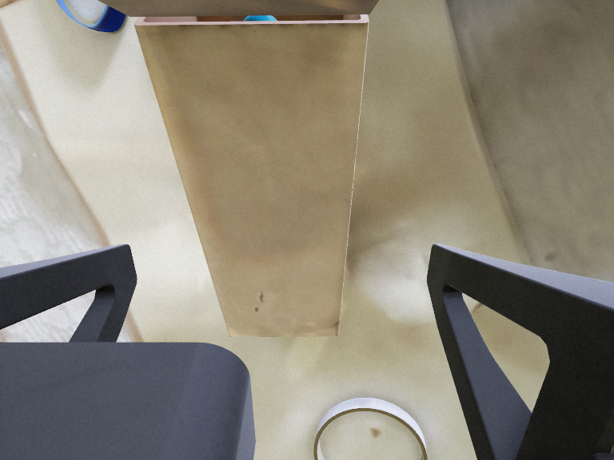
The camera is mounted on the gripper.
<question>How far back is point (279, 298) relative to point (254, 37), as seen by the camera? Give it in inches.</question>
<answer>Roughly 3.6 inches</answer>
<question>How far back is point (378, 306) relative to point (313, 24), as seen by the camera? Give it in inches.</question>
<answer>Roughly 6.7 inches</answer>
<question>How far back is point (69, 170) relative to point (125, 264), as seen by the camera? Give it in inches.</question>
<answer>Roughly 6.7 inches</answer>
